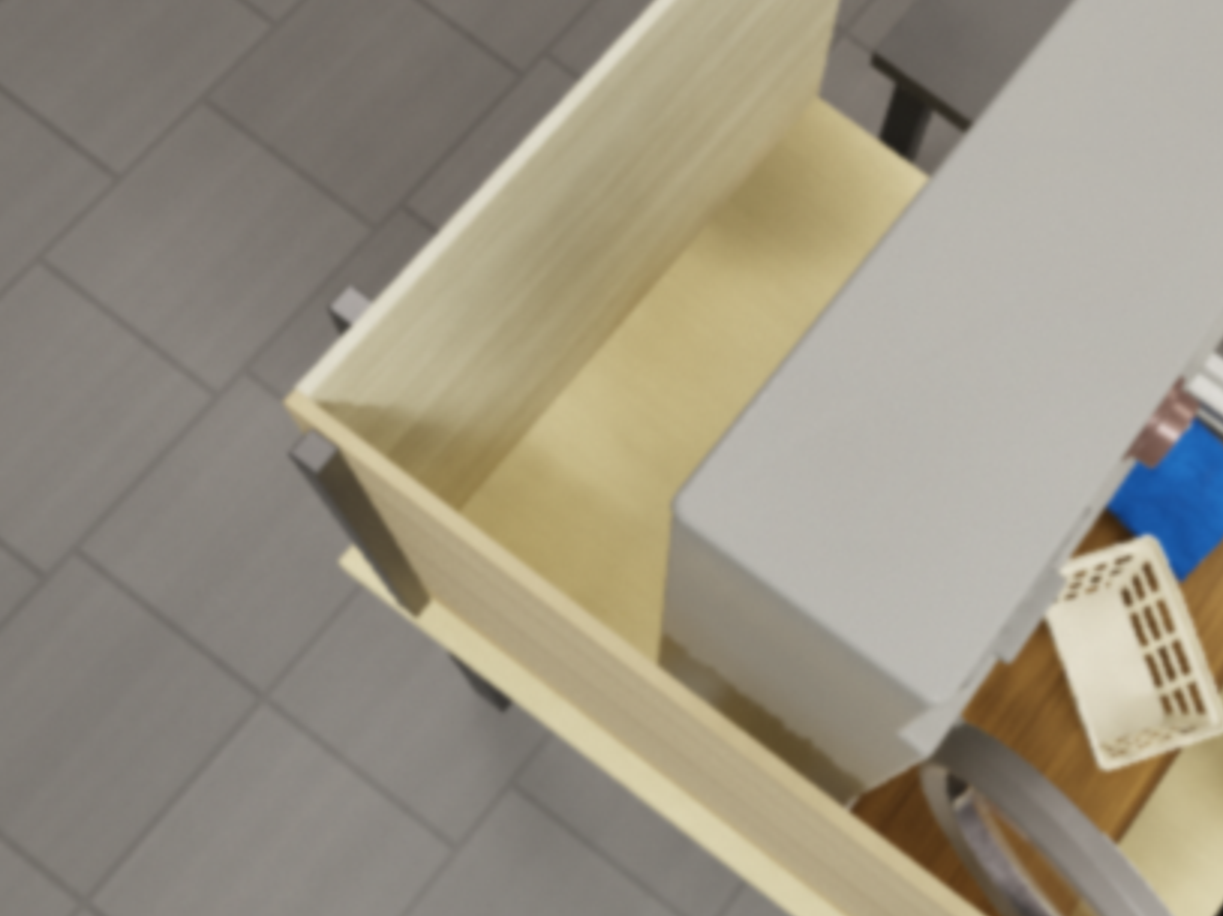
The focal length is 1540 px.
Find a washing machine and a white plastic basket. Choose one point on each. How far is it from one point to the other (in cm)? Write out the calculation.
Washing machine: pixel (975, 470), depth ~ 66.1 cm
White plastic basket: pixel (1083, 623), depth ~ 114.6 cm
Offset across the image ~ 16.7 cm
Depth offset = 114.6 - 66.1 = 48.5 cm
Distance = sqrt(offset across the image**2 + depth offset**2) = sqrt(16.7**2 + 48.5**2) = 51.3 cm
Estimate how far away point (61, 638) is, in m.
1.895
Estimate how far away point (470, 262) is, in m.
0.915
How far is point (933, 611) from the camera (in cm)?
64.2
